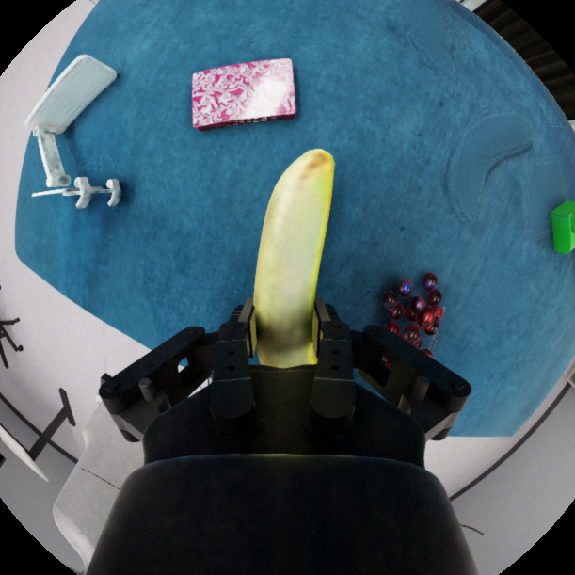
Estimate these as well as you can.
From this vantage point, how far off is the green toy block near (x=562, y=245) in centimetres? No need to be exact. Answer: about 19 centimeters
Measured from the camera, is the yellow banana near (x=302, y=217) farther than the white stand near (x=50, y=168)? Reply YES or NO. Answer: NO
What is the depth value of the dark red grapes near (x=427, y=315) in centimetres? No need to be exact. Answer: about 20 centimeters
